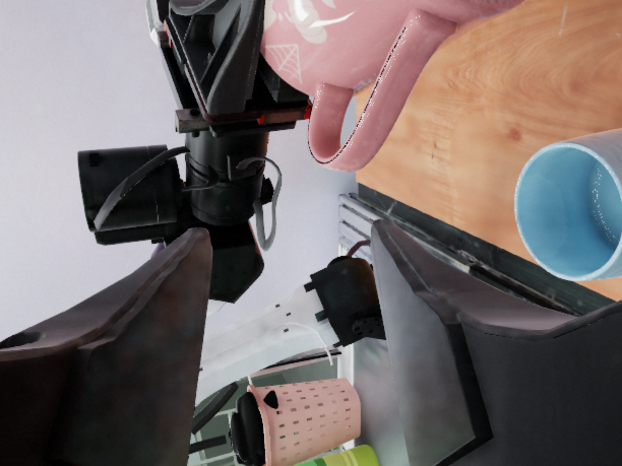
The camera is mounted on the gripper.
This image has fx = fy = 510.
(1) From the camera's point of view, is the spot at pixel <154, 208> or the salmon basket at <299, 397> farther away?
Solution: My answer is the salmon basket at <299, 397>.
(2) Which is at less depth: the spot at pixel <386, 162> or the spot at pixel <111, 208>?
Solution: The spot at pixel <111, 208> is nearer.
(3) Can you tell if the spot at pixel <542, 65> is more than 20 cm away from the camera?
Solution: yes
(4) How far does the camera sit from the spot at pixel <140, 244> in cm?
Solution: I'd say 80.2 cm.
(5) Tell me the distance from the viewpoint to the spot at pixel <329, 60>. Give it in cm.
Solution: Around 22.6 cm.
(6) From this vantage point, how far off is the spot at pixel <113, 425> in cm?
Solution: The spot at pixel <113, 425> sits about 8.0 cm away.
